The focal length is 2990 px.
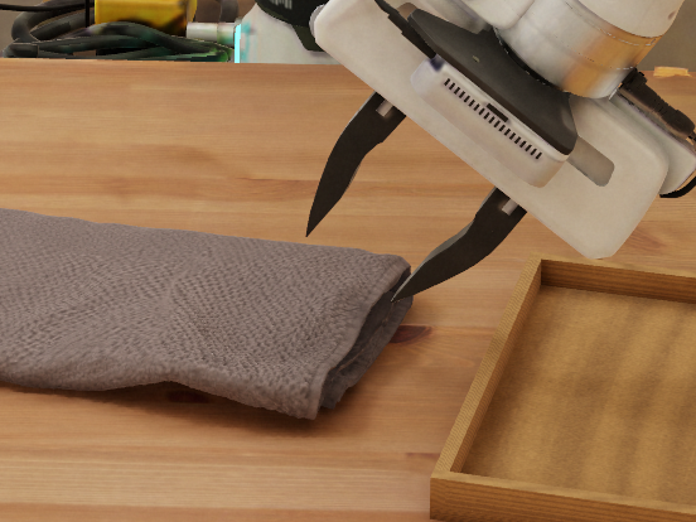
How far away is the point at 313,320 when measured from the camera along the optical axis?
1.656 metres

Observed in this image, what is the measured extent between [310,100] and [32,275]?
1.073 feet

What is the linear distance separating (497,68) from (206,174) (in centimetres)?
41.0

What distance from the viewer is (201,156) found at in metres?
1.915

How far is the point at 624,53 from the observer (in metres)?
1.515

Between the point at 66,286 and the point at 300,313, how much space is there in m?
0.148

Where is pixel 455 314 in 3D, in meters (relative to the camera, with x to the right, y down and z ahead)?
(0.062, 0.031, 1.730)

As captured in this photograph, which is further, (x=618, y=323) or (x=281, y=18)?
(x=281, y=18)

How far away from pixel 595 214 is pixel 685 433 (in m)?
0.129

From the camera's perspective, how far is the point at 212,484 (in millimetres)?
1563

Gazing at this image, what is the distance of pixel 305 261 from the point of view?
5.617 feet

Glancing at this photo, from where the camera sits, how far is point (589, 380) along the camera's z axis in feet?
5.404

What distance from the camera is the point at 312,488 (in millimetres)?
1560

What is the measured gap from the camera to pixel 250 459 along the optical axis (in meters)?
1.586

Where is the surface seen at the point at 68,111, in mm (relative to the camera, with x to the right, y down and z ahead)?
(-185, -99, 1976)

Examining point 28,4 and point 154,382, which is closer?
point 154,382

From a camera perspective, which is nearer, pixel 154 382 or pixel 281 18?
pixel 154 382

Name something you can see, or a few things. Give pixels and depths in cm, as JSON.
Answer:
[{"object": "towel", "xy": [34, 332], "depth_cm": 166.7}, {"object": "wooden tray wall", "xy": [673, 517], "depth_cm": 149.8}]
